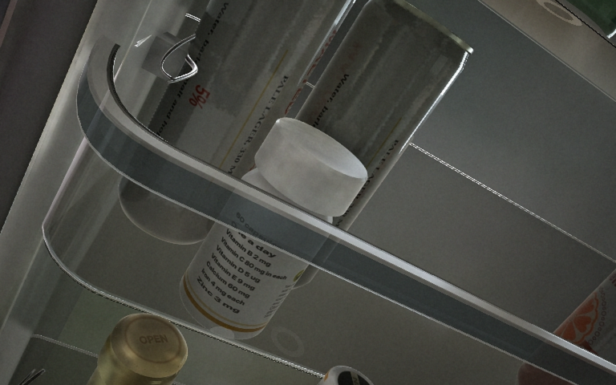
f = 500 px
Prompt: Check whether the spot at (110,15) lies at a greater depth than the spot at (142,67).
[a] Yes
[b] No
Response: b

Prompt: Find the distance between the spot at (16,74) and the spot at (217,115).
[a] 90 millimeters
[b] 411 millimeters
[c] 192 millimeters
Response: a

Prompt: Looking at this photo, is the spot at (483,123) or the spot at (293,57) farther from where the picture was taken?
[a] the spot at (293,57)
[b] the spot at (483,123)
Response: b

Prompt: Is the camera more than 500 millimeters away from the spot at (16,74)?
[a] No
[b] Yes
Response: a

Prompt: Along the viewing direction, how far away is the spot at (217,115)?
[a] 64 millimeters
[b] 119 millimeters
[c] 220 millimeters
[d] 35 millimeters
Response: c

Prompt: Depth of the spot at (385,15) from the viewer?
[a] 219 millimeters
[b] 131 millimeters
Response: a

